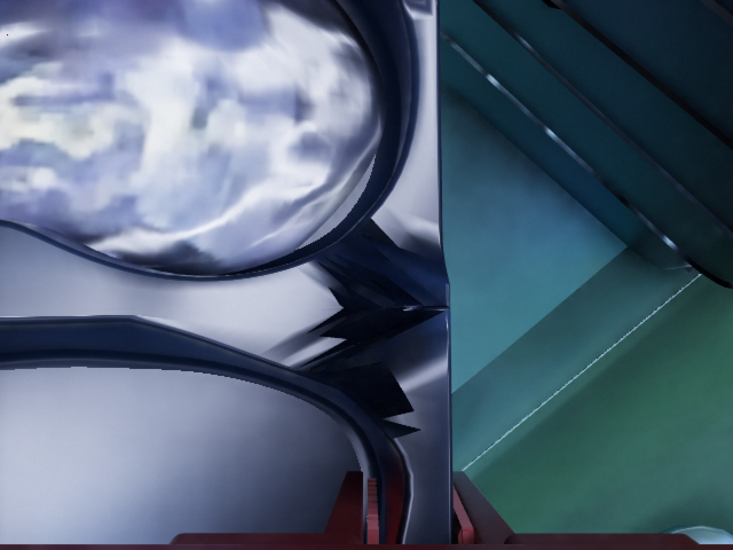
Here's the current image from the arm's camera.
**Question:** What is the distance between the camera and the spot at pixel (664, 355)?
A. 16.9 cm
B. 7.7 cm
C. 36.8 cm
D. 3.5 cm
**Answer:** C

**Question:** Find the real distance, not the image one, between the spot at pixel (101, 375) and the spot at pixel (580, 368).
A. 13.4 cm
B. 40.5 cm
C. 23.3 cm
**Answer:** C

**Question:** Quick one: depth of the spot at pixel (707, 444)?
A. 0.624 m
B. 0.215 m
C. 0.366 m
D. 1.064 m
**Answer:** C

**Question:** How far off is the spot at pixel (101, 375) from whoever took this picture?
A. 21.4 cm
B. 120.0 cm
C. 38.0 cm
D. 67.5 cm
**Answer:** A

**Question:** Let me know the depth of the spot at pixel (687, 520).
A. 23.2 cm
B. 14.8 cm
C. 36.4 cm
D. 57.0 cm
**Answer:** C

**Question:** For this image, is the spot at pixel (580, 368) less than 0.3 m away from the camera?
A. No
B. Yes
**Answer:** A

